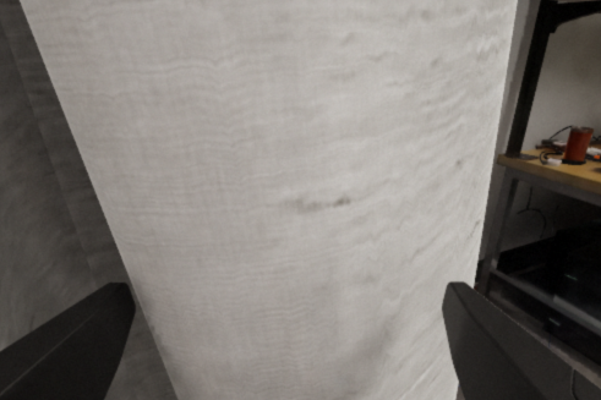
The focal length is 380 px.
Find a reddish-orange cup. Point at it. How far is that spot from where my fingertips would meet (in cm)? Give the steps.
Where the fingertips would meet: pixel (288, 296), depth ≈ 10.4 cm
Reddish-orange cup: pixel (583, 141), depth ≈ 160.4 cm
Ahead = object depth - fingertip depth = 160.4 - 10.4 = 150.0 cm
Right of the fingertips ≈ 111.3 cm
Down from the fingertips ≈ -44.3 cm
Distance = √(ahead² + right² + down²) = √(150.0² + 111.3² + (-44.3)²) = 192.0 cm
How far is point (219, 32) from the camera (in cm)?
6.3
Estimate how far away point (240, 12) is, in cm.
6.2
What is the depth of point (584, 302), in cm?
166.0
